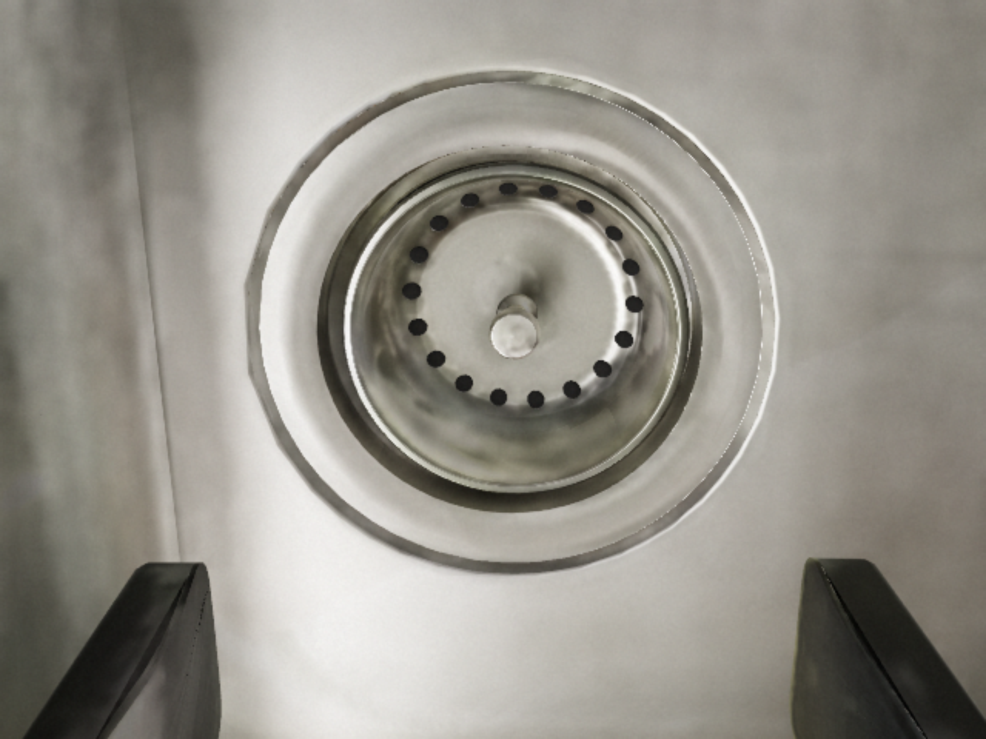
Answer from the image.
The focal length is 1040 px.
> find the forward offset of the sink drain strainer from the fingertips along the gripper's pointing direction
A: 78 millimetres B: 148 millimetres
B: 148 millimetres
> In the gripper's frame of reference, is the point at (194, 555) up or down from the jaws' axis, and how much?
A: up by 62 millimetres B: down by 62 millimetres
B: down by 62 millimetres
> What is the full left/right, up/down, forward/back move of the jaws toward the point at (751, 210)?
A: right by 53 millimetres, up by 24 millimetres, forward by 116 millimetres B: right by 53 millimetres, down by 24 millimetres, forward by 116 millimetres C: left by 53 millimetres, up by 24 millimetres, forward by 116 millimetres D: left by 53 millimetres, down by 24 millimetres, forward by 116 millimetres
A: right by 53 millimetres, up by 24 millimetres, forward by 116 millimetres
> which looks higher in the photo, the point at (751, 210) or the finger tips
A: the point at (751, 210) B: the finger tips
A: the point at (751, 210)
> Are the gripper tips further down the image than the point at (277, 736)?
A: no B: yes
A: no
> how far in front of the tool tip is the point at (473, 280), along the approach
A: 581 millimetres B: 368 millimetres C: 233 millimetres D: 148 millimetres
D: 148 millimetres
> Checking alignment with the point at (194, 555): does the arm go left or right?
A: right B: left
B: left
